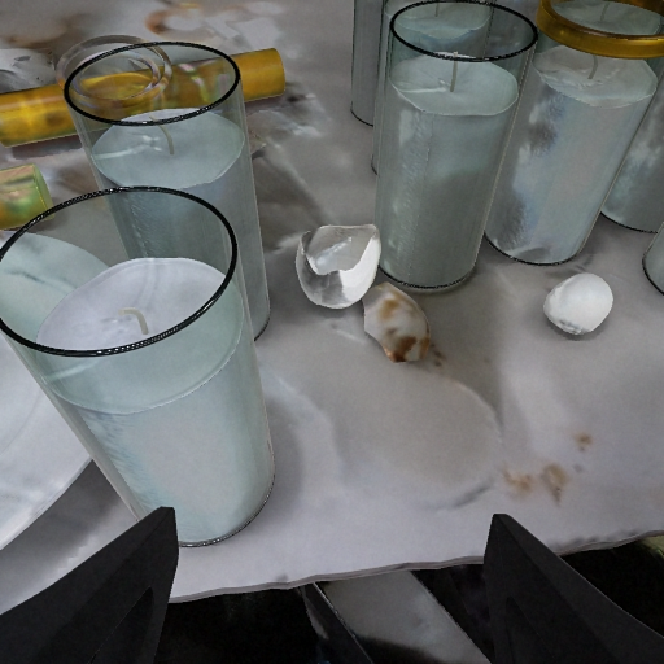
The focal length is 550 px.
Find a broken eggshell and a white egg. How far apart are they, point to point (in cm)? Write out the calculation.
Broken eggshell: pixel (331, 253), depth ≈ 34.6 cm
White egg: pixel (575, 295), depth ≈ 30.6 cm
Difference in the image plane ≈ 14.0 cm
Depth difference = 34.6 - 30.6 = 4.0 cm
Straight-line distance = √(difference in the image plane² + depth difference²) = √(14.0² + 4.0²) = 14.6 cm
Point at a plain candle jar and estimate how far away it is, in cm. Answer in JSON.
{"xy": [134, 358], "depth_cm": 13.7}
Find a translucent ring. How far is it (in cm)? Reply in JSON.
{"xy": [92, 43], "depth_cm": 43.2}
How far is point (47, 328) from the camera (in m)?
0.178
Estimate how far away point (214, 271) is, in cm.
19.4
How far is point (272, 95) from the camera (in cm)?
48.0
